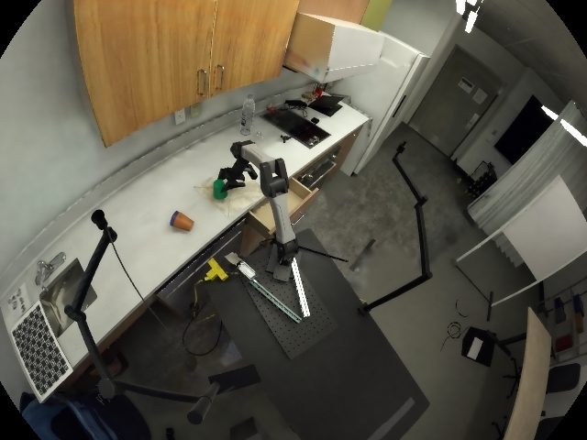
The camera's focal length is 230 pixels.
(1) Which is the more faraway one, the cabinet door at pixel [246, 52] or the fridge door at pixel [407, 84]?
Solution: the fridge door
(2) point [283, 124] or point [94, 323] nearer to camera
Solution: point [94, 323]
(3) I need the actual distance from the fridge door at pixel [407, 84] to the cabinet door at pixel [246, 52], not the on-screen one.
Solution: 1.67 m
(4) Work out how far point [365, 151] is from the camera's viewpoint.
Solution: 2.46 m
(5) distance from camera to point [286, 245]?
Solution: 0.91 m
